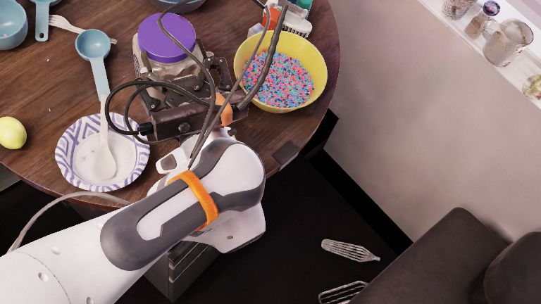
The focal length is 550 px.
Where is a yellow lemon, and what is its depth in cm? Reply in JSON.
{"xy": [9, 129], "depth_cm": 89.5}
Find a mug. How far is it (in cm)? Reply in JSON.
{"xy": [499, 53], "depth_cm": 138.7}
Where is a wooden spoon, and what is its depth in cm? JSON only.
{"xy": [101, 164], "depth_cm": 93.3}
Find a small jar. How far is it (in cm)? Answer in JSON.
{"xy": [489, 10], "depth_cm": 137.5}
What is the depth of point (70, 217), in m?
1.96
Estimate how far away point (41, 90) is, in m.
0.98
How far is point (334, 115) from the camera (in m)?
2.15
